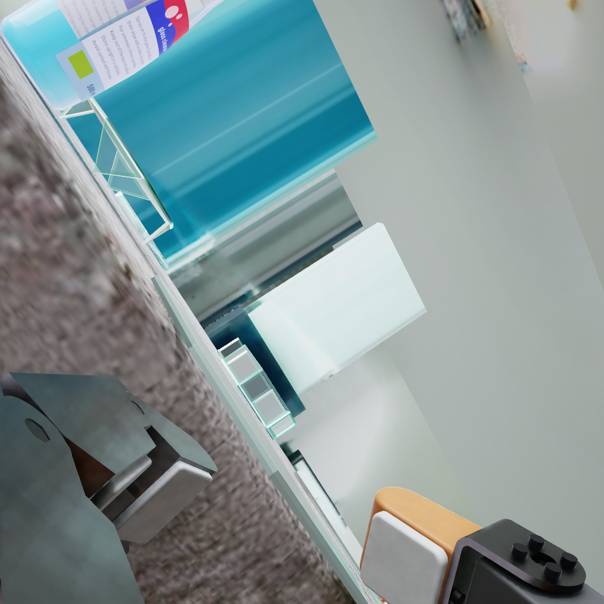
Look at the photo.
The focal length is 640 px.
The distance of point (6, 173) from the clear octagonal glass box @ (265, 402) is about 706 mm.
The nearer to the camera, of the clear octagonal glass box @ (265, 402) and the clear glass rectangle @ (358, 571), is the clear glass rectangle.
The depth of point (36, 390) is 108 mm.
